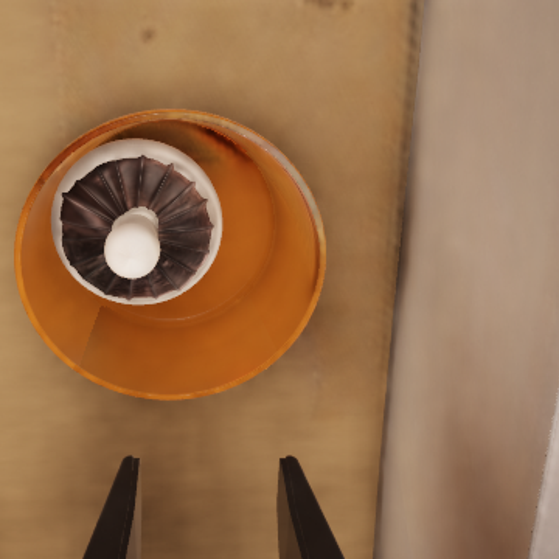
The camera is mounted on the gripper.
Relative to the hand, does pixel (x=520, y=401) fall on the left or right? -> right
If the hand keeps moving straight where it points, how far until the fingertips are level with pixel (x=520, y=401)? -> about 17 mm
